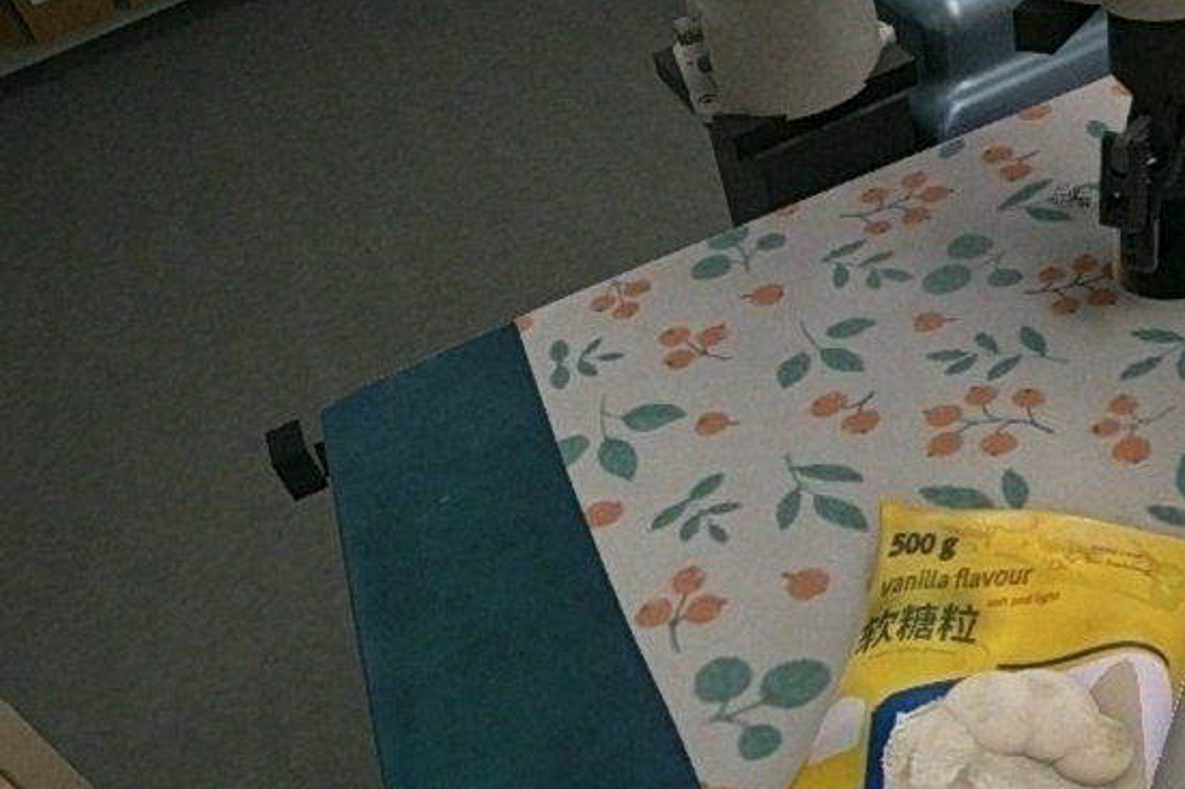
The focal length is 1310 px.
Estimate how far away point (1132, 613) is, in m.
0.621
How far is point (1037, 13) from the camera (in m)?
0.755
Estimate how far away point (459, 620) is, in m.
0.816
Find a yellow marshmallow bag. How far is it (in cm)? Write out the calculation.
Pixel: (973, 742)
Edge pixels: (848, 660), (1163, 744)
Apparent size = sqrt((1163 - 848)^2 + (744 - 660)^2) = 326 px
True size ≈ 15.6 cm
Depth = focal length * true size / apparent size = 1310 * 15.6 / 326 = 62.7 cm
